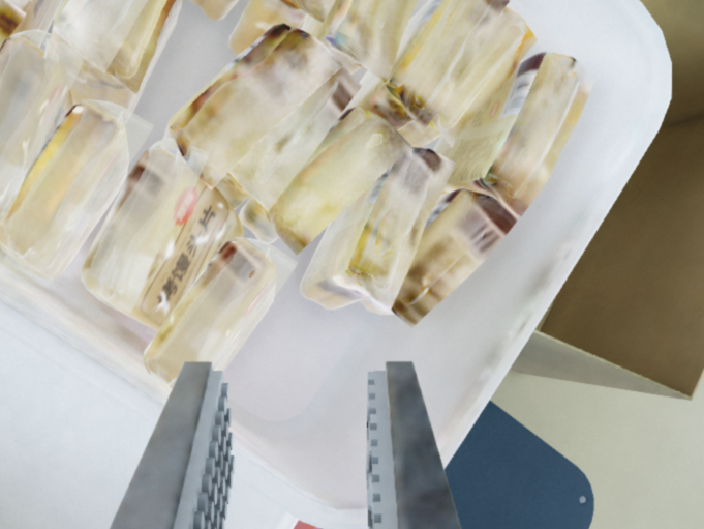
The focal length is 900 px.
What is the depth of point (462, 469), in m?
1.275
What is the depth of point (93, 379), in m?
0.262
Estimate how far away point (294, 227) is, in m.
0.303
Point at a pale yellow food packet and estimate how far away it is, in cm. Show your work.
Pixel: (240, 307)
Opposite edges: (164, 387), (269, 244)
Size in pixels = √((269 − 164)² + (387 − 244)²) = 177 px
Physical size ≈ 5.6 cm
Depth = focal length × physical size / size in pixels = 900 × 5.6 / 177 = 28.5 cm
